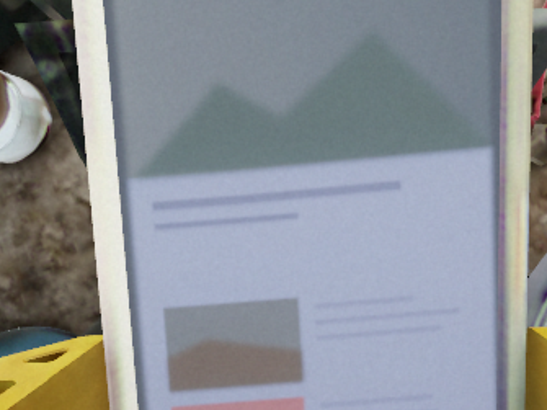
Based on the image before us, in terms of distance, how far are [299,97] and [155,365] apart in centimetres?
5.6

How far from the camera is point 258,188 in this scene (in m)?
0.085

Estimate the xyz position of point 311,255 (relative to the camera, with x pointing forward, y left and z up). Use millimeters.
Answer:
(84, -7, -9)

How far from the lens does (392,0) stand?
0.083 m

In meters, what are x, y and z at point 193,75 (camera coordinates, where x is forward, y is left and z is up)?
(0.086, 0.014, 0.022)

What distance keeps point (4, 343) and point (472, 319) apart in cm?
29.6

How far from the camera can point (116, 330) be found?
0.283 feet

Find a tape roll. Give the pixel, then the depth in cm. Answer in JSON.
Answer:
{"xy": [20, 108], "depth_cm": 27.7}

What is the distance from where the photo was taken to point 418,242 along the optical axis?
8.2cm

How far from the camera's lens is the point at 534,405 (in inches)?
3.11

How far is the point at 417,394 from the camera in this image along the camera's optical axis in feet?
0.266

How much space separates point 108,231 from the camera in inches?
3.42

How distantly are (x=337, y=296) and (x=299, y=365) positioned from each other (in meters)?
0.015

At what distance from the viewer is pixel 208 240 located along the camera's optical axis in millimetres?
85

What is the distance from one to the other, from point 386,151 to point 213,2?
0.040 metres
